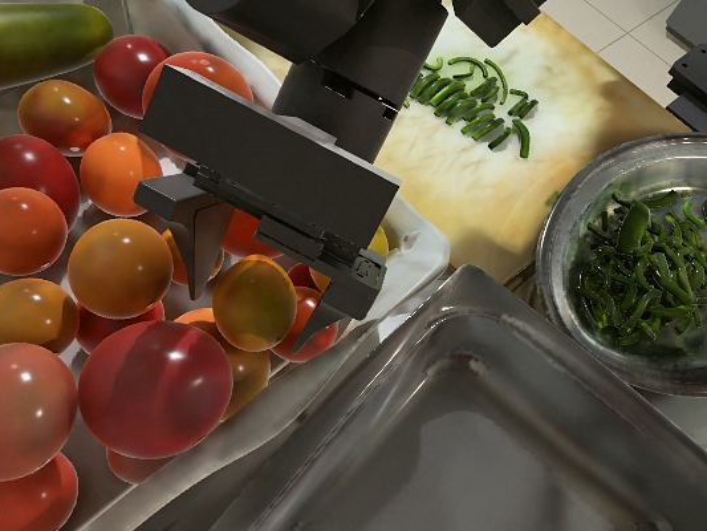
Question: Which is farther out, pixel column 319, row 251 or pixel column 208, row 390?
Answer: That's pixel column 208, row 390.

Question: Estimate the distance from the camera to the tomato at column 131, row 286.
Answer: That's 338mm.

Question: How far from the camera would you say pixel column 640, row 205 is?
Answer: About 520mm from the camera.

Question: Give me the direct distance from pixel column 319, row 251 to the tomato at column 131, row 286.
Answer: My estimate is 136mm.

